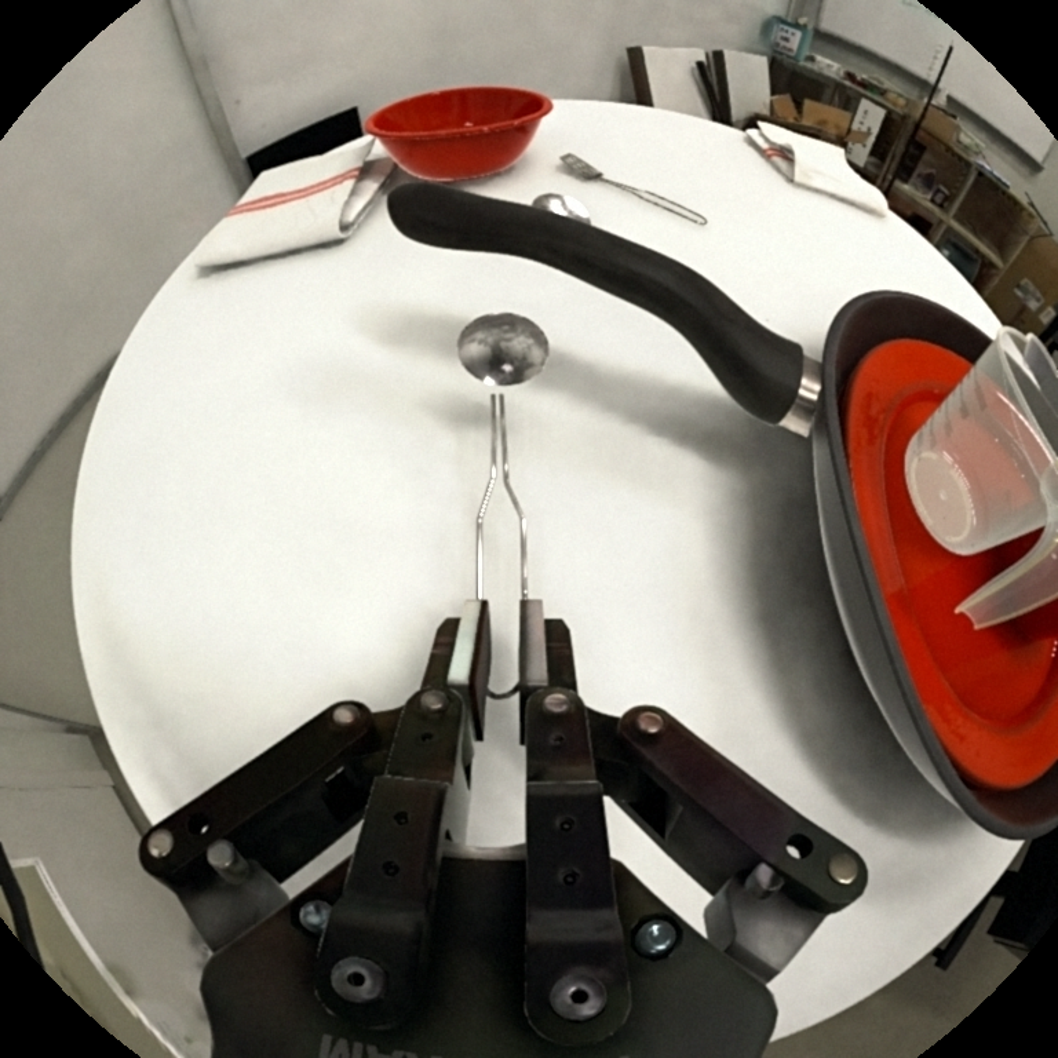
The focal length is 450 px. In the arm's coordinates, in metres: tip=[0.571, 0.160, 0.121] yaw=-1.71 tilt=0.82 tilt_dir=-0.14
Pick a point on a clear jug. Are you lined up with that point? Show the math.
Clear jug: at (974, 473)
Spot straight below the gripper: (510, 642)
Error right in the image ≈ 0.183 m
Error up in the image ≈ 0.041 m
Image right, in the arm's axes = (cos(yaw), sin(yaw)) = (cos(-1.71), sin(-1.71)) = (-0.139, -0.990)
Image up, in the arm's axes = (-sin(yaw), cos(yaw)) = (0.990, -0.139)
Move = error right × image right + error up × image up = 0.183 × (-0.139, -0.990) + 0.041 × (0.990, -0.139) = (0.015, -0.187) m
Goal = tip + move = (0.571, 0.160) + (0.015, -0.187) = (0.586, -0.027) m
Distance to move = √(0.015² + (-0.187)²) = 0.188 m
Lined up (within 0.02 m)? 0.188 ≥ 0.02, so no
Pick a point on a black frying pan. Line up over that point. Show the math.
Black frying pan: at (725, 339)
Spot straight below the gripper: (510, 642)
Error right in the image ≈ 0.079 m
Error up in the image ≈ 0.096 m
Image right, in the arm's axes = (cos(yaw), sin(yaw)) = (cos(-1.71), sin(-1.71)) = (-0.139, -0.990)
Image up, in the arm's axes = (-sin(yaw), cos(yaw)) = (0.990, -0.139)
Move = error right × image right + error up × image up = 0.079 × (-0.139, -0.990) + 0.096 × (0.990, -0.139) = (0.084, -0.092) m
Goal = tip + move = (0.571, 0.160) + (0.084, -0.092) = (0.655, 0.068) m
Distance to move = √(0.084² + (-0.092)²) = 0.125 m
Already lined up (within 0.02 m)? 0.125 ≥ 0.02, so no
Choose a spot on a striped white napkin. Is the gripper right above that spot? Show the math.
Striped white napkin: at (321, 200)
Spot straight below the gripper: (510, 642)
Error right in the image ≈ -0.162 m
Error up in the image ≈ 0.329 m
Image right, in the arm's axes = (cos(yaw), sin(yaw)) = (cos(-1.71), sin(-1.71)) = (-0.139, -0.990)
Image up, in the arm's axes = (-sin(yaw), cos(yaw)) = (0.990, -0.139)
Move = error right × image right + error up × image up = -0.162 × (-0.139, -0.990) + 0.329 × (0.990, -0.139) = (0.348, 0.115) m
Goal = tip + move = (0.571, 0.160) + (0.348, 0.115) = (0.919, 0.275) m
Distance to move = √(0.348² + 0.115²) = 0.367 m
Lined up (within 0.02 m)? 0.367 ≥ 0.02, so no
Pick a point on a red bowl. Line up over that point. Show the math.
Red bowl: at (473, 146)
Spot straight below the gripper: (510, 642)
Error right in the image ≈ -0.036 m
Error up in the image ≈ 0.348 m
Image right, in the arm's axes = (cos(yaw), sin(yaw)) = (cos(-1.71), sin(-1.71)) = (-0.139, -0.990)
Image up, in the arm's axes = (-sin(yaw), cos(yaw)) = (0.990, -0.139)
Move = error right × image right + error up × image up = -0.036 × (-0.139, -0.990) + 0.348 × (0.990, -0.139) = (0.350, -0.013) m
Goal = tip + move = (0.571, 0.160) + (0.350, -0.013) = (0.921, 0.147) m
Distance to move = √(0.350² + (-0.013)²) = 0.350 m
Already lined up (within 0.02 m)? 0.350 ≥ 0.02, so no
